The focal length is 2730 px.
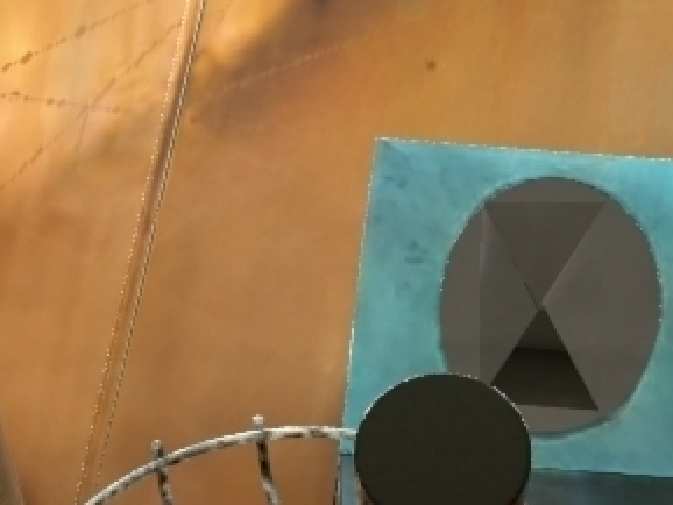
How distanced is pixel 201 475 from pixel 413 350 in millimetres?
150

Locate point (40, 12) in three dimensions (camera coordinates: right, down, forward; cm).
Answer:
(-11.0, -8.9, 102.1)

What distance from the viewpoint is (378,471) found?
2.186 feet

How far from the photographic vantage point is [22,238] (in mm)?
973

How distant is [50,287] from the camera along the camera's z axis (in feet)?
3.159

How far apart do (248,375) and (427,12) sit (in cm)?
16.4

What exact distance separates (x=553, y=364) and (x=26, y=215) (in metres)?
0.196

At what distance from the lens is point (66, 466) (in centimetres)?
92.8

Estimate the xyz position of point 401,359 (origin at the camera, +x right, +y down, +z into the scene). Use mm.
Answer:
(19, 31, 799)

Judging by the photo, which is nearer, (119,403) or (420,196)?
(420,196)

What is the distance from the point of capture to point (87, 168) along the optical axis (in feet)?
3.238

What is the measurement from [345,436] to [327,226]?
0.793 ft

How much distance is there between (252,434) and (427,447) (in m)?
0.083

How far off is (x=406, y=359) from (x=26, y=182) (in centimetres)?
23.5

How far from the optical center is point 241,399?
939 mm

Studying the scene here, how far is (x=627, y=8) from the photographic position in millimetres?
1016

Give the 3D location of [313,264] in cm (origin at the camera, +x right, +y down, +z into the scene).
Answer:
(-0.8, 0.4, 96.5)

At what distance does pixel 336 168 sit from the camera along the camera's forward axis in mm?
984

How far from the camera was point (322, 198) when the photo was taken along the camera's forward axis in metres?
0.978
